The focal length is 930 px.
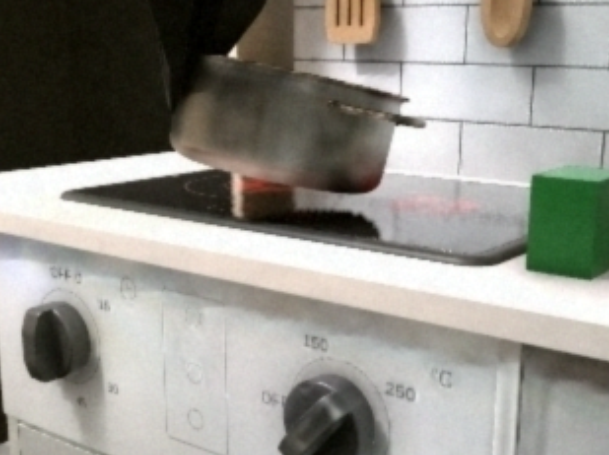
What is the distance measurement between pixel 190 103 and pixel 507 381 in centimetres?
20.7

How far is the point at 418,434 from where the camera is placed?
364mm

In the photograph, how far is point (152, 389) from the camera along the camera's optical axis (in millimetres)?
461

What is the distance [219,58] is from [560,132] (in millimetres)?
252

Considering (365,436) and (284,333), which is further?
(284,333)

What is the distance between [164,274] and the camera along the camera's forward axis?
17.41 inches

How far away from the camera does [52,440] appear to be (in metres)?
0.523

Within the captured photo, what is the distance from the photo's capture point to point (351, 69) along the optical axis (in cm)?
67.5

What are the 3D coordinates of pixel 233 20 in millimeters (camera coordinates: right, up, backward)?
(-32, 95, -432)

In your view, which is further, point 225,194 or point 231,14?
point 225,194

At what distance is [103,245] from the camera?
17.77 inches

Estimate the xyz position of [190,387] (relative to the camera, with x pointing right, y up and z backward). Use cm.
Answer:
(-5.5, -7.7, -44.3)

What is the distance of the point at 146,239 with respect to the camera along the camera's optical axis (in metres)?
0.431

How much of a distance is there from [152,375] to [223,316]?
0.063 meters

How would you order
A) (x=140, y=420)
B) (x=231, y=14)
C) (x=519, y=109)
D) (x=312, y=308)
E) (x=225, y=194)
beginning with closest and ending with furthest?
(x=312, y=308)
(x=231, y=14)
(x=140, y=420)
(x=225, y=194)
(x=519, y=109)

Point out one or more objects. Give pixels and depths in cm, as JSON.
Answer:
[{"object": "oven knob", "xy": [332, 420], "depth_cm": 36.1}, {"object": "silver pot", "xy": [288, 132], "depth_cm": 42.8}, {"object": "green block", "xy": [580, 217], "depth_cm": 35.1}, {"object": "wooden spoon", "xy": [507, 12], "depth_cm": 57.5}]

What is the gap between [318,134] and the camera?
1.415 ft

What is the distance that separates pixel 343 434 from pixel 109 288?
0.525 feet
